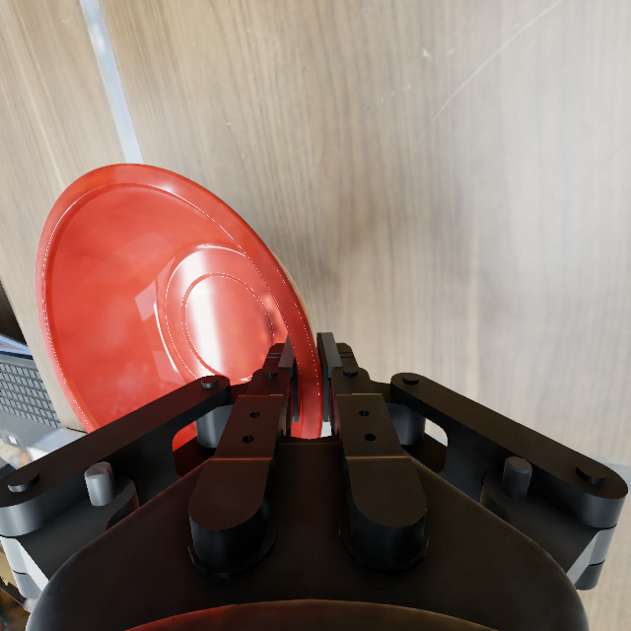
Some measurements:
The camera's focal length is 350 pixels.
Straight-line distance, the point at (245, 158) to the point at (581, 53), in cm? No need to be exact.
About 19 centimeters

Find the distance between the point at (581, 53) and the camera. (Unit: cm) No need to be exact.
About 16 centimeters

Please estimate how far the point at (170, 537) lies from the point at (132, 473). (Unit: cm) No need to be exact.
About 3 centimeters

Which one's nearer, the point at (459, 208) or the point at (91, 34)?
The point at (459, 208)

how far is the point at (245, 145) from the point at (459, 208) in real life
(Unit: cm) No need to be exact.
About 15 centimeters

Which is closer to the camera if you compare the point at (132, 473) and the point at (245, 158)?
The point at (132, 473)

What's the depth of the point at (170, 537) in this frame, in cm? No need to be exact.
About 6 centimeters

